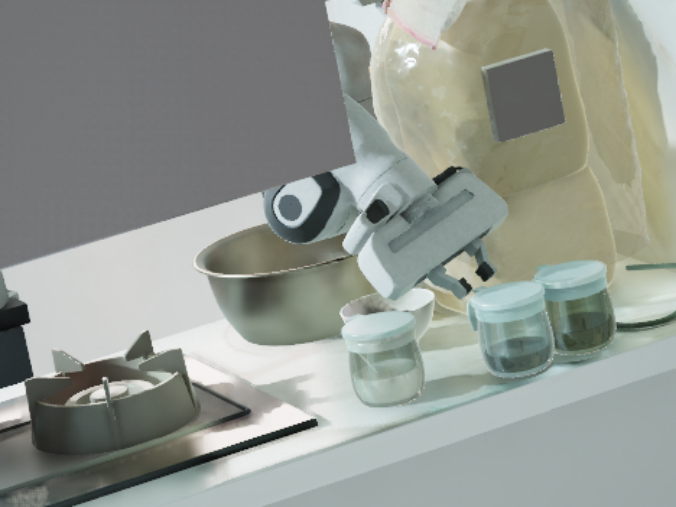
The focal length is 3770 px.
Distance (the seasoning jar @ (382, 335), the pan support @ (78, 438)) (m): 0.4
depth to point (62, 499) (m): 4.2
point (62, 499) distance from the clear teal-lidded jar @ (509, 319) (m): 0.6
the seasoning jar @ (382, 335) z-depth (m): 4.3
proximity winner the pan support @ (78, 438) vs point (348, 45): pan support @ (78, 438)
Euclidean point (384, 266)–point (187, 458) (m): 0.3
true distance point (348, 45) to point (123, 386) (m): 0.9
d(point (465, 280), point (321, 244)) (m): 0.5
